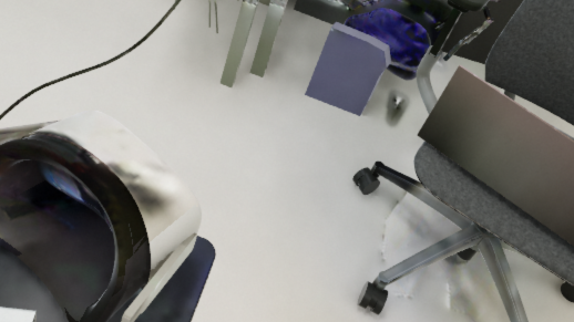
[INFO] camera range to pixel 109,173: 17.8 inches
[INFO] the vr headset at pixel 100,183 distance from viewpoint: 17.4 inches
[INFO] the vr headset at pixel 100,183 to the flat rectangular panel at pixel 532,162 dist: 38.0 inches
